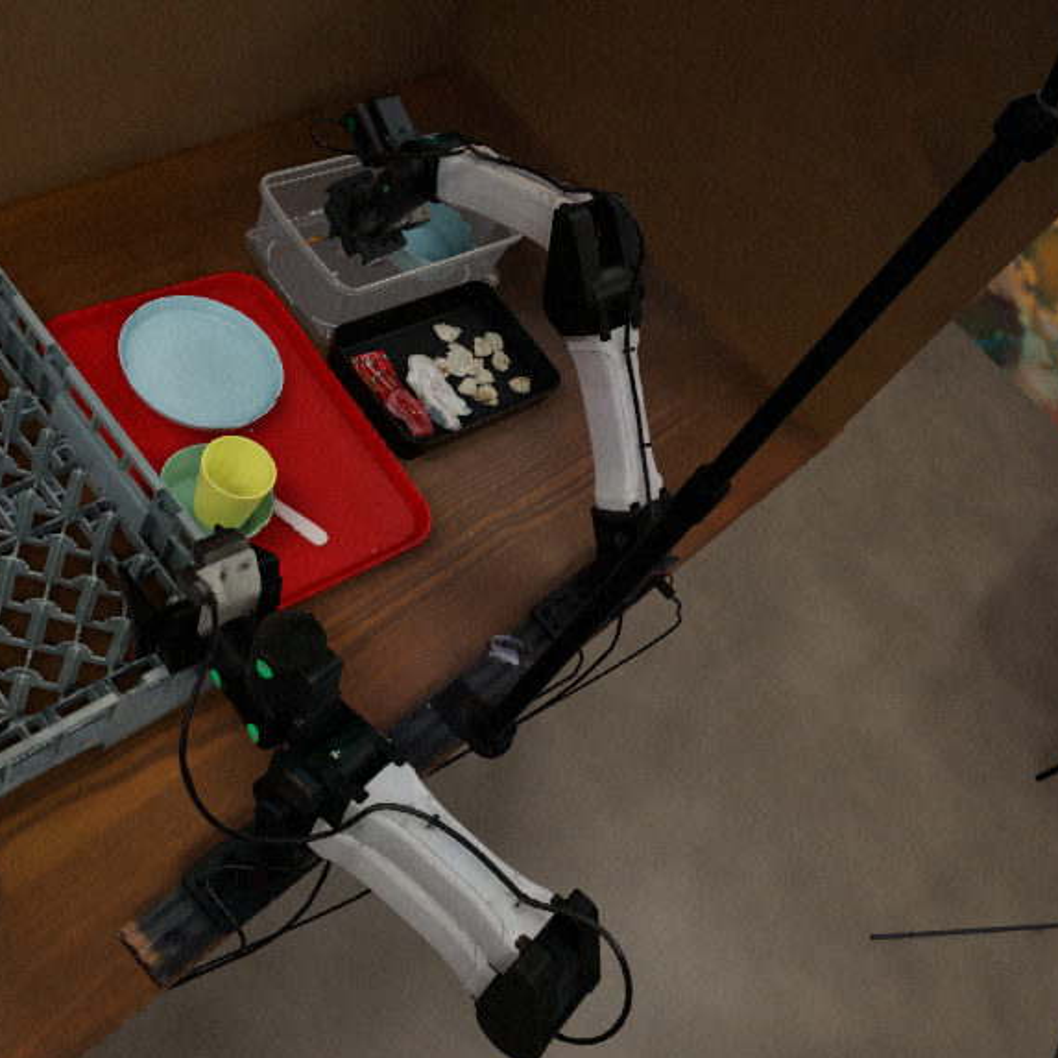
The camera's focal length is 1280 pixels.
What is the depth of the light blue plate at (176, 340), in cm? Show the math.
Actual size ~ 18.4 cm
Edges: (120, 337), (280, 390)
Apparent size = sqrt((280 - 120)**2 + (390 - 337)**2) = 169 px
Distance = focal length * actual size / apparent size = 1280 * 18.4 / 169 = 139.4 cm
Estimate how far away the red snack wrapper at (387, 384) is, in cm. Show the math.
Actual size ~ 12.8 cm
Edges: (365, 354), (424, 435)
Apparent size = sqrt((424 - 365)**2 + (435 - 354)**2) = 100 px
Distance = focal length * actual size / apparent size = 1280 * 12.8 / 100 = 163.8 cm
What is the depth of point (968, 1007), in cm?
243.9
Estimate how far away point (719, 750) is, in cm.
249.7
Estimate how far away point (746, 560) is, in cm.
279.0
